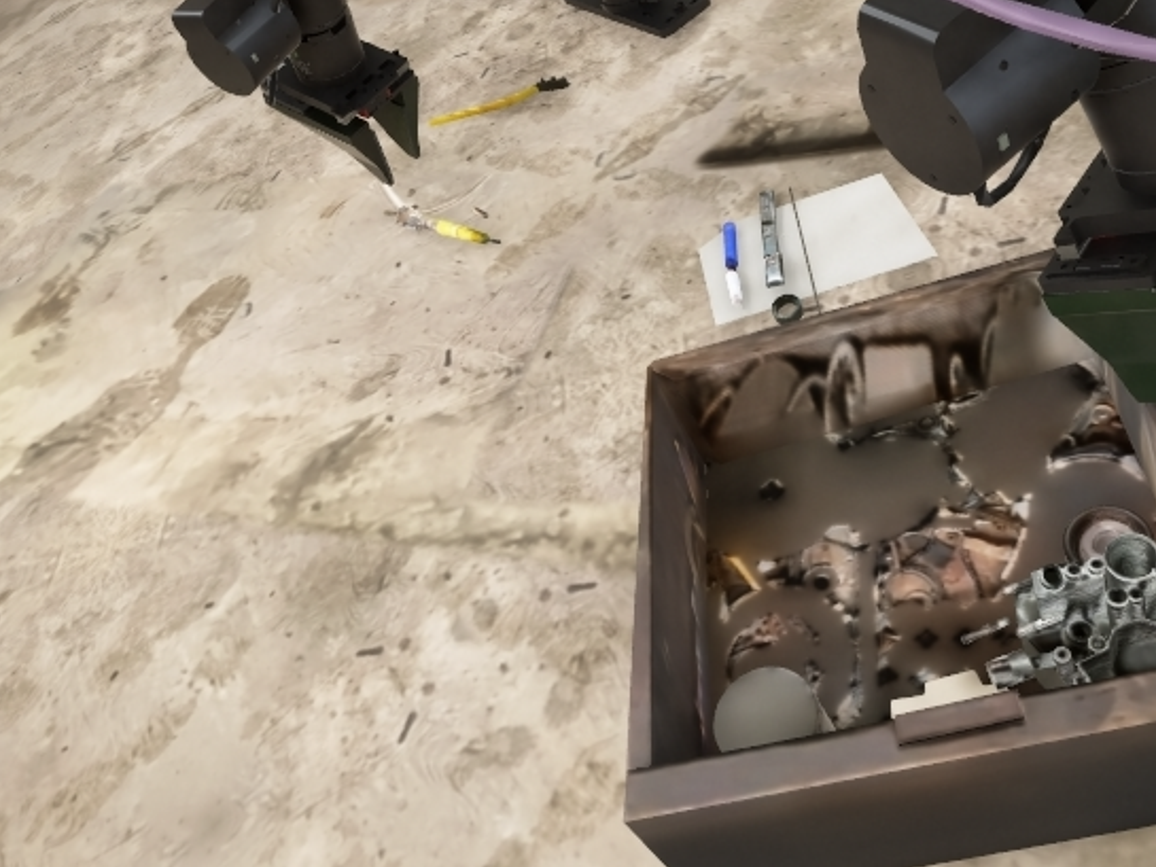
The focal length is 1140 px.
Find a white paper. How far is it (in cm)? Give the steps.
Pixel: (870, 210)
Edge pixels: (806, 249), (909, 214)
Size in pixels = √((909 − 806)² + (249 − 214)²) = 109 px
True size ≈ 8.2 cm
Depth = focal length × true size ÷ size in pixels = 1140 × 8.2 ÷ 109 = 85.8 cm
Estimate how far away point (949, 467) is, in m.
0.67
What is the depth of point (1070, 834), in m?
0.52
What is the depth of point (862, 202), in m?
0.88
